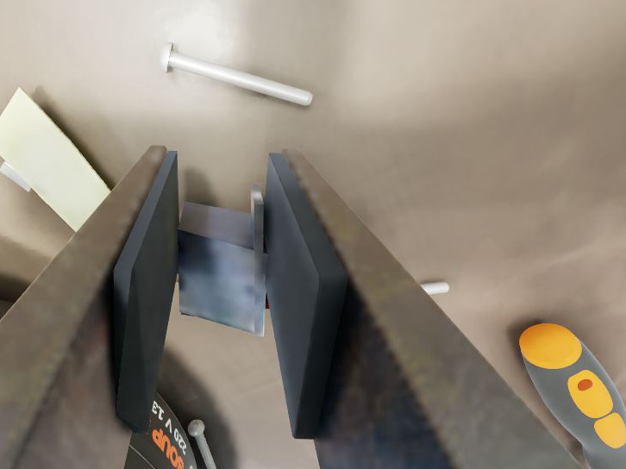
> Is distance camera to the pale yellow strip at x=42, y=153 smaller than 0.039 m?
No.
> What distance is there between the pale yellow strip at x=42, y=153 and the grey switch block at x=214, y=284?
Approx. 0.060 m.
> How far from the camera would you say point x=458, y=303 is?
Approx. 0.148 m.
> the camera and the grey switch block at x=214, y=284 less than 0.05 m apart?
No.
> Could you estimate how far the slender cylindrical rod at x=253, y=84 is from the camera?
Approx. 0.097 m.
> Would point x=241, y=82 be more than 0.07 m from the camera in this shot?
Yes.
